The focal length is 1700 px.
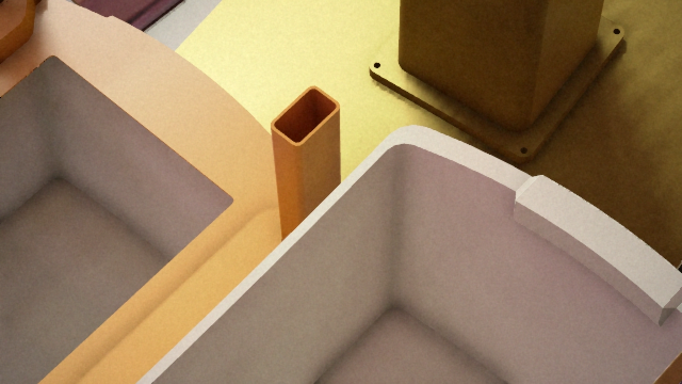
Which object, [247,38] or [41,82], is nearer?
[41,82]

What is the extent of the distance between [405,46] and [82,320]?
0.55 m

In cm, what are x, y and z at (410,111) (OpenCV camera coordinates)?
(6.4, -7.4, 156.1)

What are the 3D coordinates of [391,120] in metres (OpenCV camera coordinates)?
(0.046, -0.066, 1.557)

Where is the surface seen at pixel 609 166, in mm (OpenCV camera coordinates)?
(241, -23, 1529)

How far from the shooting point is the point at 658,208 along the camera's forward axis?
150.6cm

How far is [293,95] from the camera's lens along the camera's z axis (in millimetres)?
1572

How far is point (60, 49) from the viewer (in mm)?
1019

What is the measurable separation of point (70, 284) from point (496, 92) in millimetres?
531

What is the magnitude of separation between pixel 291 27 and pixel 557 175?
293 mm

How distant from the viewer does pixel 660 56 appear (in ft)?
5.22

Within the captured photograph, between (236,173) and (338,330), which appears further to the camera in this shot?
(236,173)

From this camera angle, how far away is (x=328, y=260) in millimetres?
817

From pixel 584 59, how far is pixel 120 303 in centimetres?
64.0

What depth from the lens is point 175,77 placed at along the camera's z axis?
39.66 inches

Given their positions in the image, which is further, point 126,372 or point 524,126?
point 524,126

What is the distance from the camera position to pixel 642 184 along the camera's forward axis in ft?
4.98

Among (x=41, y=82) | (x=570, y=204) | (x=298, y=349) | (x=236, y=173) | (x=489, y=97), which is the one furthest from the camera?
(x=489, y=97)

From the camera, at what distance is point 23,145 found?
1.09 m

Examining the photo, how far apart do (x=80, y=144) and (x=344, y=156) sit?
1.543ft

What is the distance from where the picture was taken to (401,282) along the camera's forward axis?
881 millimetres

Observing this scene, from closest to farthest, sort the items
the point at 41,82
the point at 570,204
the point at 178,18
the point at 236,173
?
1. the point at 570,204
2. the point at 236,173
3. the point at 41,82
4. the point at 178,18

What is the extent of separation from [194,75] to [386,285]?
20.5 cm
